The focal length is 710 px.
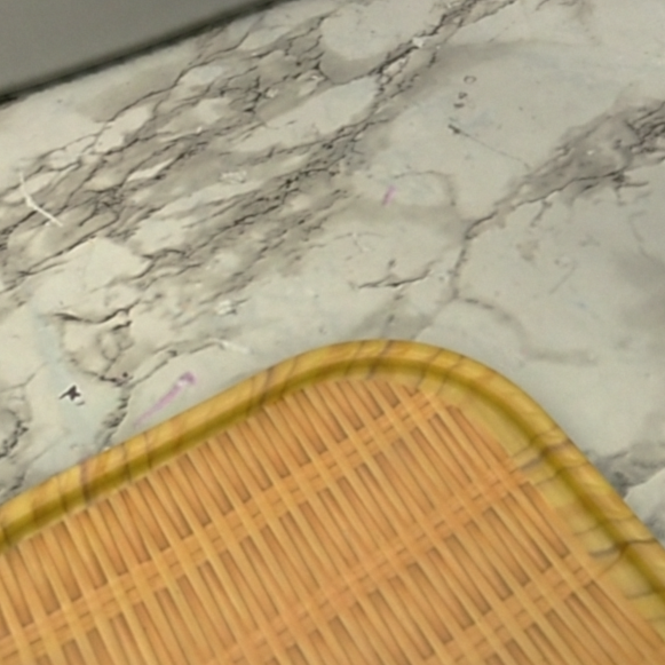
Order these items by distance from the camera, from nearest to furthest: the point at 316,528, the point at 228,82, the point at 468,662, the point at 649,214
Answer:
the point at 468,662, the point at 316,528, the point at 649,214, the point at 228,82

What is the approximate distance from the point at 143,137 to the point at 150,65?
5.2cm

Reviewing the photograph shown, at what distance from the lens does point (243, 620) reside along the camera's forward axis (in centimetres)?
19.3

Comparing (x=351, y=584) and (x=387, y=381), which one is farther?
(x=387, y=381)

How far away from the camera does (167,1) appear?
0.375 metres

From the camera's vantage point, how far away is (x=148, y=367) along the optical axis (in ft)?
0.830

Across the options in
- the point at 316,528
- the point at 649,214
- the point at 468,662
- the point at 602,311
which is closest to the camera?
the point at 468,662

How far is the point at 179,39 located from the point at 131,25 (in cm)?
2.4

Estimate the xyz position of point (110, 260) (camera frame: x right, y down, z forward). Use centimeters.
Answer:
(-8.7, -2.8, 28.3)

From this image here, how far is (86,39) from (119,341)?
18.0 cm

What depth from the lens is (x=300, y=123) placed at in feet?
1.061

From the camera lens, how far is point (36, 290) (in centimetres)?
27.6

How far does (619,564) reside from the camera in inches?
7.18

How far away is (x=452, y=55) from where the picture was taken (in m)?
0.345

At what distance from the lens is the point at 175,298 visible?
27.0 centimetres

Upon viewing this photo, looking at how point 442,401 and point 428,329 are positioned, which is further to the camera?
point 428,329

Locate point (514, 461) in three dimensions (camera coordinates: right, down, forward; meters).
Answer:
(0.053, 0.038, 0.203)

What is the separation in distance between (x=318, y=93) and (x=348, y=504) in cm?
20.6

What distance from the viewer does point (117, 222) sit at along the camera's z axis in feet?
0.966

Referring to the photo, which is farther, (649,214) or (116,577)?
(649,214)

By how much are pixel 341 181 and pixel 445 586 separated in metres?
0.175

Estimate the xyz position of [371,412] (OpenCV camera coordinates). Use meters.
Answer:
(0.012, 0.025, 0.217)

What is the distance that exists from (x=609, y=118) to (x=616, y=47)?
5.2 centimetres
